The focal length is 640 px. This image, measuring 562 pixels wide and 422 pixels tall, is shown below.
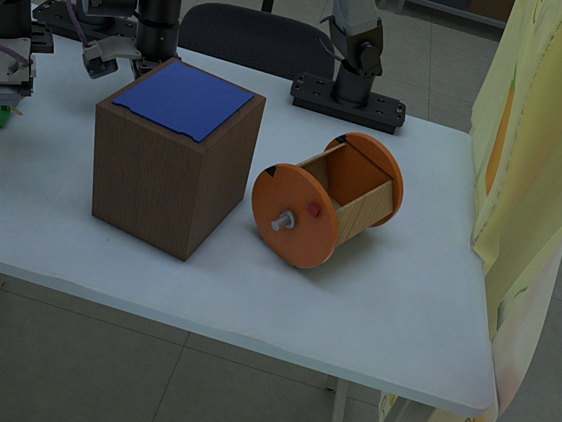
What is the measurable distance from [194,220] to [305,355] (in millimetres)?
193

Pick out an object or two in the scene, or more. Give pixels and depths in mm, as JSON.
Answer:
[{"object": "drum", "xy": [326, 184], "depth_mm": 877}, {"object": "blue rectangular sheet", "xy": [186, 99], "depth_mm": 717}, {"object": "block", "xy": [138, 180], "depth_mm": 711}]

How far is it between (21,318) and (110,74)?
76.7 centimetres

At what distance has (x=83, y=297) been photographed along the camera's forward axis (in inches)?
27.60

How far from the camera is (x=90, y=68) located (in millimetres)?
863

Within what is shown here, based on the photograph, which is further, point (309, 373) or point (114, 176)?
point (309, 373)

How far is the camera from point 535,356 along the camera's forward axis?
1.801 metres

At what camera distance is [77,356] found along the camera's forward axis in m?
1.482

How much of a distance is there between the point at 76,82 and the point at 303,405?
0.920m

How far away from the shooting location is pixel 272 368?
5.165ft

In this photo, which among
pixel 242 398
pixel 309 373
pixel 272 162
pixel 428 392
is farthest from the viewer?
pixel 309 373

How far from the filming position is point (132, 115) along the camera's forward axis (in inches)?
26.62

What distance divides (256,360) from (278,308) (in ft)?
2.931

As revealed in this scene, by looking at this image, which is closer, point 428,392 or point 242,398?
point 428,392

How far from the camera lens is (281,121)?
1042 millimetres

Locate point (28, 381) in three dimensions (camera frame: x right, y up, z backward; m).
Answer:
(-0.558, -0.377, -1.406)

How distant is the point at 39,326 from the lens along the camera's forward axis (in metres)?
1.520

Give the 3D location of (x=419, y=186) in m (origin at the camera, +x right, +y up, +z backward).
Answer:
(0.214, 0.037, -0.983)
